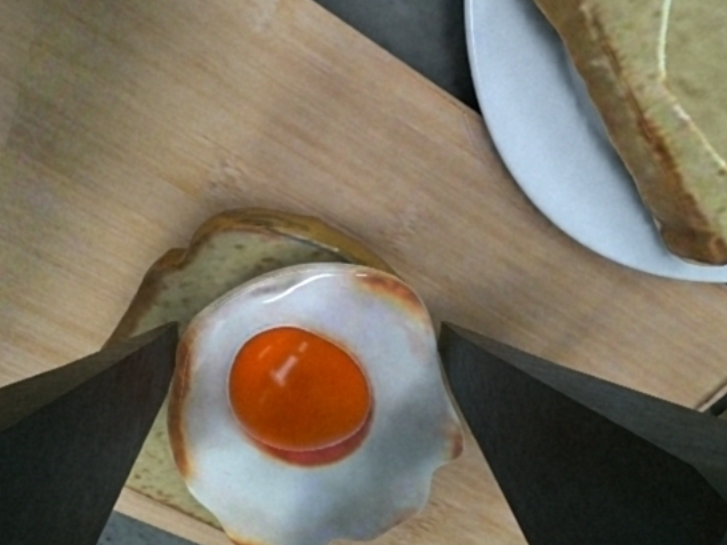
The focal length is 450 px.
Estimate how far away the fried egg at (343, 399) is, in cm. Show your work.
True size ≈ 8.5 cm
Endpoints: (170, 448), (440, 372)
Size in the image = √((440 − 170)² + (448 − 372)²) = 280 px
Distance = focal length × true size ÷ size in the image = 450 × 8.5 ÷ 280 = 13.7 cm
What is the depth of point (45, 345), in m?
0.177
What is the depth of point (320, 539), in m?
0.151
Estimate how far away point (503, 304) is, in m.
0.167
